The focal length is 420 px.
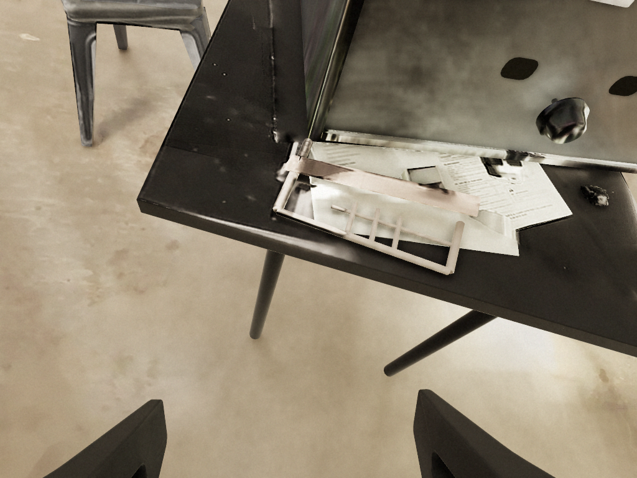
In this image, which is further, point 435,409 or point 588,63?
point 588,63

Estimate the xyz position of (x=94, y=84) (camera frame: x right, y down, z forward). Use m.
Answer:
(-0.593, -0.409, 1.108)

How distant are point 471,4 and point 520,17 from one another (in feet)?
0.16

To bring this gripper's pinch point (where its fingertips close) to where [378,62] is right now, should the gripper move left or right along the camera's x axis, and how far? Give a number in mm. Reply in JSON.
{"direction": "right", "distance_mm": 63}

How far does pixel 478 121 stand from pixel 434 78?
0.09m

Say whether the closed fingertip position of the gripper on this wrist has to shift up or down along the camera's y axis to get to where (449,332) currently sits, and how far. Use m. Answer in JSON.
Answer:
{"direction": "down", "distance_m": 0.131}

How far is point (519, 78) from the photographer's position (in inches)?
16.46

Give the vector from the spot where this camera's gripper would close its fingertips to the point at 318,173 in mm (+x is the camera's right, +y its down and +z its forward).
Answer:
(7, -112, 320)

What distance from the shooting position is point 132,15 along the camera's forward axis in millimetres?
980

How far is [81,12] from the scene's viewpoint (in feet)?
3.13

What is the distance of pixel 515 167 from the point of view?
0.52m

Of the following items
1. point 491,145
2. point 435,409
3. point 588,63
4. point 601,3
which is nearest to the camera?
point 435,409

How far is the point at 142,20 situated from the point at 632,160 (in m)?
1.03

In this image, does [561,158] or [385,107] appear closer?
[385,107]

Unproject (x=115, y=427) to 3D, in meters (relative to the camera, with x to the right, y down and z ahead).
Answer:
(-0.043, 0.040, 0.089)

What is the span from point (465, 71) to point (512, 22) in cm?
5.7

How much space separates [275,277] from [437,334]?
13.94 inches

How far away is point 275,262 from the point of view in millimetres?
687

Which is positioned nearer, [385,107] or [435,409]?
[435,409]

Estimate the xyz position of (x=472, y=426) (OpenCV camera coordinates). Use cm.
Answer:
(3.2, 3.8, 8.6)

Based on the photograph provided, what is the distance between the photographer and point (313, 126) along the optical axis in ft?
1.48

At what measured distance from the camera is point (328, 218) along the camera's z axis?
1.390ft

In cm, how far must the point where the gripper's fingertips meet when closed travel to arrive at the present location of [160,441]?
3.3

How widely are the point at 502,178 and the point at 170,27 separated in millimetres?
889

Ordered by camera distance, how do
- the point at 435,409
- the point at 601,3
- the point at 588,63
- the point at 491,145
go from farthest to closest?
1. the point at 491,145
2. the point at 588,63
3. the point at 601,3
4. the point at 435,409

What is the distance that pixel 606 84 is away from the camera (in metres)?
0.43

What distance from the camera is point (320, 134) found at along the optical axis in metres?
0.46
